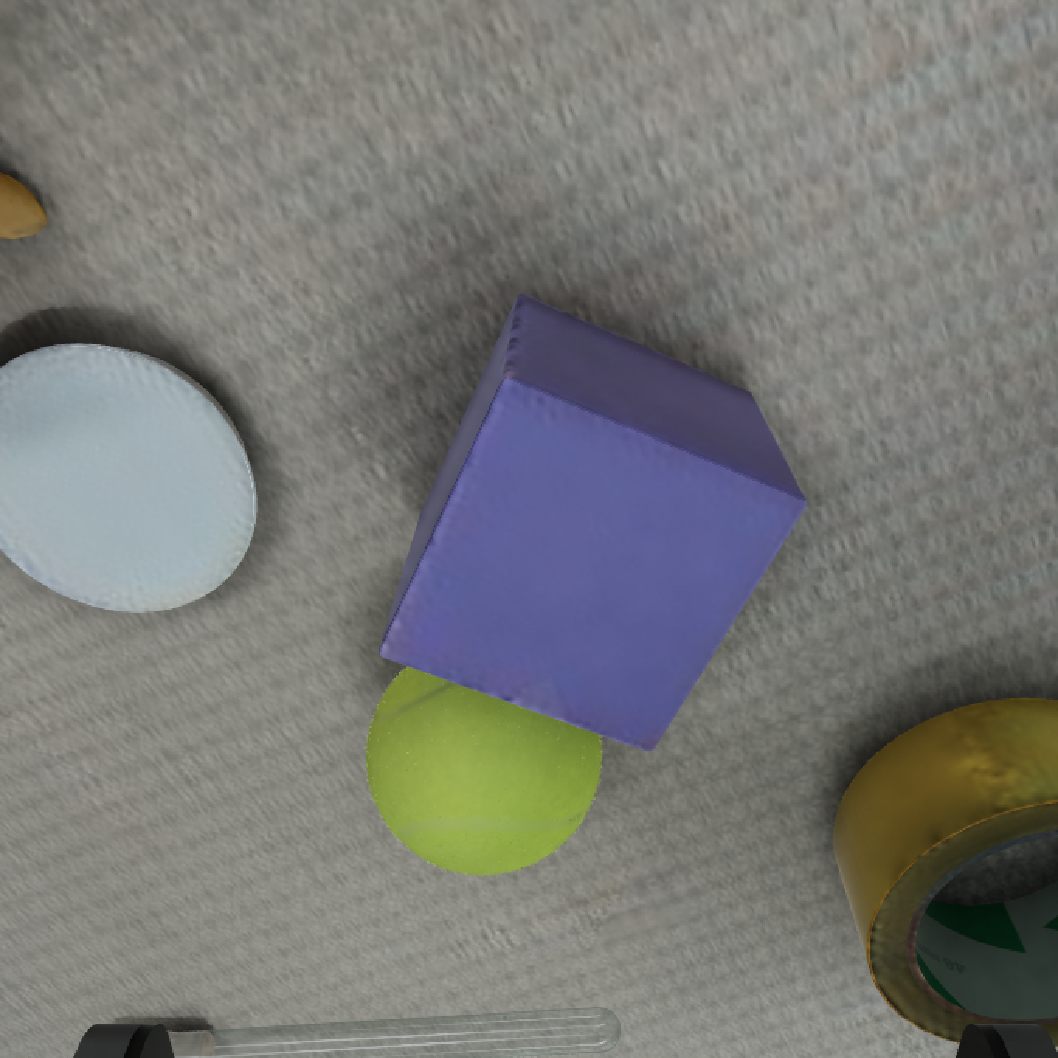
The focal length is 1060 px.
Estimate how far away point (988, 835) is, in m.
0.292
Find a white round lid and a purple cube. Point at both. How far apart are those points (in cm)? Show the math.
White round lid: pixel (120, 498), depth ~ 28.2 cm
Purple cube: pixel (652, 470), depth ~ 21.3 cm
Offset in the image plane ~ 13.4 cm
Depth offset = 28.2 - 21.3 = 6.9 cm
Straight-line distance = sqrt(offset in the image plane**2 + depth offset**2) = sqrt(13.4**2 + 6.9**2) = 15.1 cm
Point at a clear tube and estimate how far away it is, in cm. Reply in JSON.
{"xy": [473, 1037], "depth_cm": 39.0}
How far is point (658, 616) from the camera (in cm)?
23.2
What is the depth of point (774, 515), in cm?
21.8
